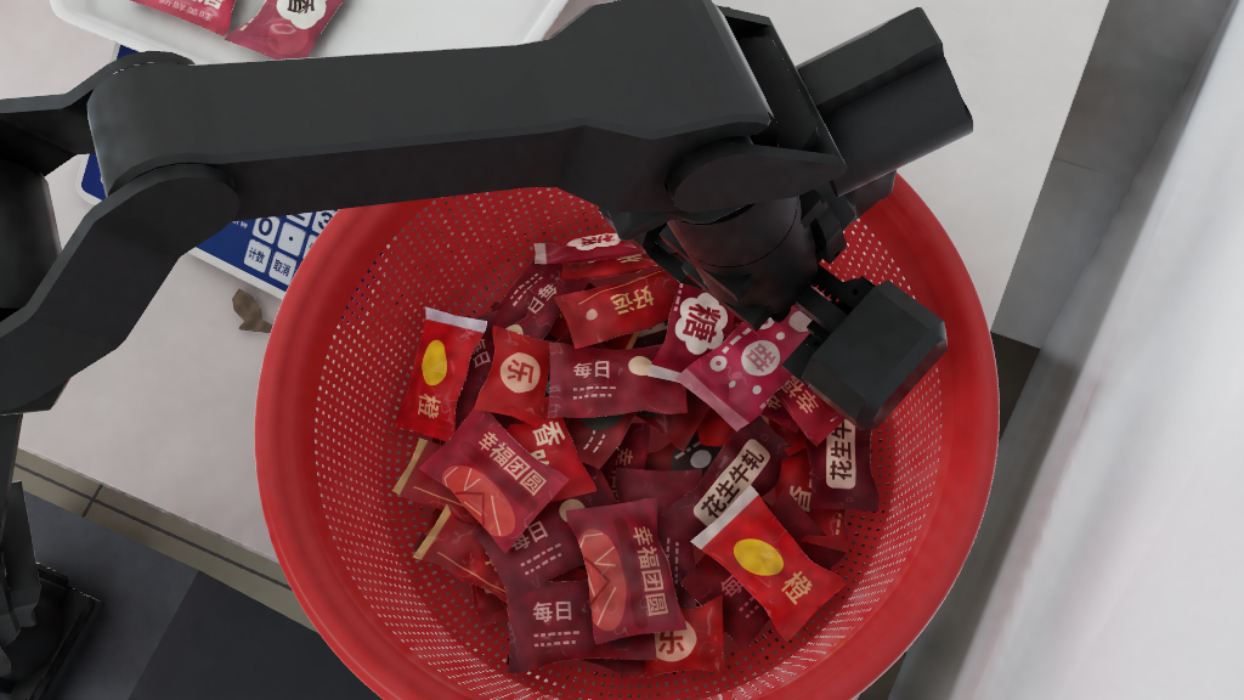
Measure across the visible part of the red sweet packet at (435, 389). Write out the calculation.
Physical span ~ 6.9 cm
Edges: (423, 433), (456, 315)
Span in pixels = sqrt((456 - 423)**2 + (433 - 315)**2) = 123 px
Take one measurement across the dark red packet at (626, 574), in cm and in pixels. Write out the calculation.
Physical span ~ 7.0 cm
Edges: (611, 505), (640, 634)
Span in pixels = sqrt((640 - 611)**2 + (634 - 505)**2) = 132 px
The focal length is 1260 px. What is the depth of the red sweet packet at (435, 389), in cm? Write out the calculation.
Depth = focal length * physical span / span in pixels = 1260 * 6.9 / 123 = 70.7 cm
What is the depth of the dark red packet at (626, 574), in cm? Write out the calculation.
Depth = focal length * physical span / span in pixels = 1260 * 7.0 / 132 = 66.8 cm
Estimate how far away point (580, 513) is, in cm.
67.1
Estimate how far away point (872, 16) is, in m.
0.821
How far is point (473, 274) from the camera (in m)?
0.754
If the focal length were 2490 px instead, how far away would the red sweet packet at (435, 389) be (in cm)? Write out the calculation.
Depth = focal length * physical span / span in pixels = 2490 * 6.9 / 123 = 139.7 cm
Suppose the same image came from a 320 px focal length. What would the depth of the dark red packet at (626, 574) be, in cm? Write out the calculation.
Depth = focal length * physical span / span in pixels = 320 * 7.0 / 132 = 17.0 cm
